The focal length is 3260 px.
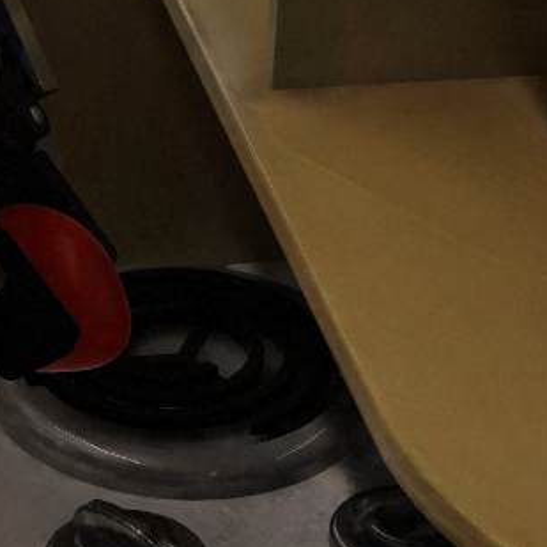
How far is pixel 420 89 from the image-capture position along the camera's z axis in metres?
0.807

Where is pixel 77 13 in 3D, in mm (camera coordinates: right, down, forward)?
(-68, -91, 1134)

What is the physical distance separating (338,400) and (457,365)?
40.9cm

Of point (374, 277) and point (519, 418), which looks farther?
point (374, 277)

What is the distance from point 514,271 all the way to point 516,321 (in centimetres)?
2.1

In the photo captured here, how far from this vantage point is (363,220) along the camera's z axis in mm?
750

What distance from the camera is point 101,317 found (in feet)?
2.666

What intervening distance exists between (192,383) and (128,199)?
0.326ft

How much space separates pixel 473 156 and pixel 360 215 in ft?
0.137

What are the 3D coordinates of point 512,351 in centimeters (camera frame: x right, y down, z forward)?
(5.2, 1.7, 70.6)

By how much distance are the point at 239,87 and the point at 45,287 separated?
69 millimetres

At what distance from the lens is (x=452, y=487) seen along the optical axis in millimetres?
660

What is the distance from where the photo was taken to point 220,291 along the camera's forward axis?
115.3 cm

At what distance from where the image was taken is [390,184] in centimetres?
76.5

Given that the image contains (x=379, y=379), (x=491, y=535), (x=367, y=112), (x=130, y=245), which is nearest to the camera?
(x=491, y=535)

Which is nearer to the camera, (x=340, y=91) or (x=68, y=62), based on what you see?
(x=340, y=91)

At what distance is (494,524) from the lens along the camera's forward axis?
0.650 metres

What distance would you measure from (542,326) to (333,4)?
0.387ft

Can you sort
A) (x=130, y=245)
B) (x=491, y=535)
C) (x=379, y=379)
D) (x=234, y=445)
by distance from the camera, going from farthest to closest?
(x=130, y=245) → (x=234, y=445) → (x=379, y=379) → (x=491, y=535)

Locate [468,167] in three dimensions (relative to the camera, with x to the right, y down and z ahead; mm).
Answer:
(46, -25, 775)

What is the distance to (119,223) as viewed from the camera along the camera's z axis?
1.184m

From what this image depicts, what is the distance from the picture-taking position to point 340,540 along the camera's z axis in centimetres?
105.1

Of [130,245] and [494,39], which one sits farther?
[130,245]
